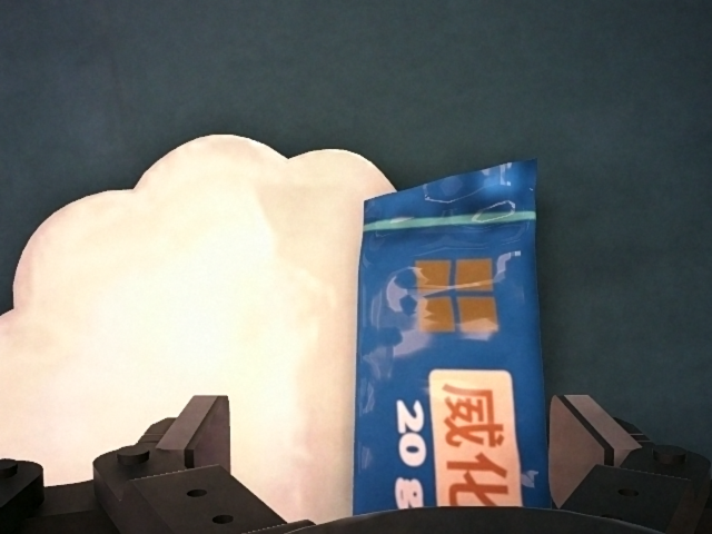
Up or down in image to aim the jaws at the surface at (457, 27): up
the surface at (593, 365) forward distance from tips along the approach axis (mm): 88
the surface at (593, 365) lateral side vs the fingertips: right
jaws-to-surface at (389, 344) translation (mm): 2 right, then 9 up, then 56 forward
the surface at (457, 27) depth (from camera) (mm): 278
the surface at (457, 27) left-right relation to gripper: right
